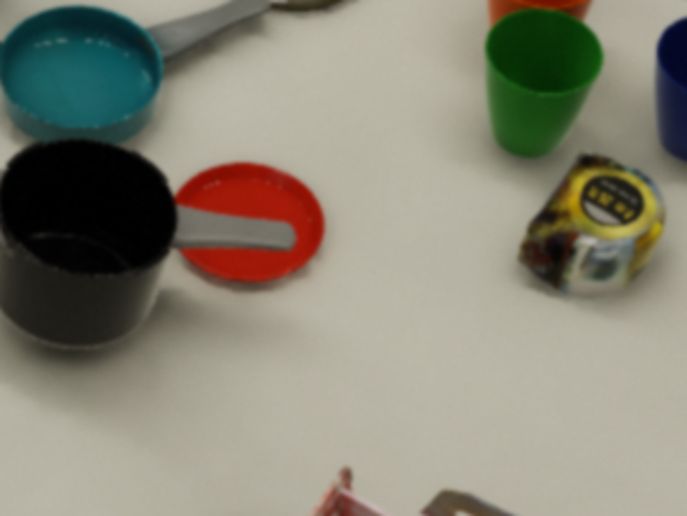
How far is the tape measure at pixel (x=590, y=256) to the surface at (x=52, y=43)? Answer: The actual distance between the tape measure at pixel (x=590, y=256) and the surface at (x=52, y=43) is close to 1.3 feet.
Need depth of the tape measure at pixel (x=590, y=256) from the camera. Answer: From the look of it, the tape measure at pixel (x=590, y=256) is 5.7 feet from the camera.
need distance the small teal saucepan at pixel (x=103, y=66) to the surface at (x=214, y=43) Answer: The 3D distance between the small teal saucepan at pixel (x=103, y=66) and the surface at (x=214, y=43) comes to 0.3 feet.
What is the distance between the camera and the surface at (x=678, y=266)? Answer: The surface at (x=678, y=266) has a depth from the camera of 5.9 feet.
Not the pixel distance, the real one: how far is the surface at (x=604, y=115) from the surface at (x=678, y=266)? Answer: Between the surface at (x=604, y=115) and the surface at (x=678, y=266), the distance is 0.4 feet.
